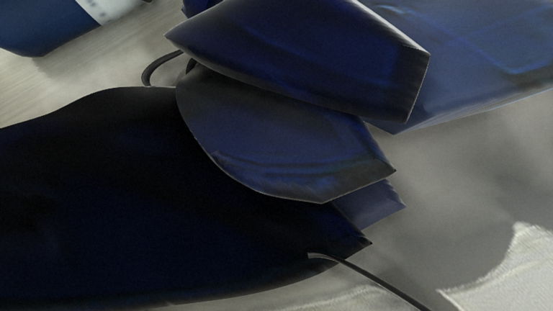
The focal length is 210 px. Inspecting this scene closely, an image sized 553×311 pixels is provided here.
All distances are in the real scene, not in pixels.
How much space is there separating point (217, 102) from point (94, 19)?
140 mm

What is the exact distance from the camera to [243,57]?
3.18 inches

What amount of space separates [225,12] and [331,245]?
0.105m

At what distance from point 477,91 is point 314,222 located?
3.13 inches

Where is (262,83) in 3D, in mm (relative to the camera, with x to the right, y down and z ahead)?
(-6, -28, 84)

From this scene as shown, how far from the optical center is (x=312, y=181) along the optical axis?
0.074 metres

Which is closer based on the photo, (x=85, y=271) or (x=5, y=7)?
(x=85, y=271)

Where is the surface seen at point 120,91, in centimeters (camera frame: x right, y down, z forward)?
(-8.2, -3.4, 11.3)

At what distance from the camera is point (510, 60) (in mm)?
81

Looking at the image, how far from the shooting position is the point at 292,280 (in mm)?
87

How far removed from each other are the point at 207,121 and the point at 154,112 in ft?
0.134

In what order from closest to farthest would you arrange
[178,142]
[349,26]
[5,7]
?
[349,26] < [178,142] < [5,7]

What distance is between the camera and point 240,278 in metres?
0.087

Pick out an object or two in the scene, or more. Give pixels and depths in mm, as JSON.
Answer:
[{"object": "dark blue cloth", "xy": [314, 39], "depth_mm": 77}]

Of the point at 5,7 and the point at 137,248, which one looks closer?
the point at 137,248

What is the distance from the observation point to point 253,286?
0.284ft

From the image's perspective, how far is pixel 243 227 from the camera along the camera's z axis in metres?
0.092

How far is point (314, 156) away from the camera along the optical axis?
0.256ft
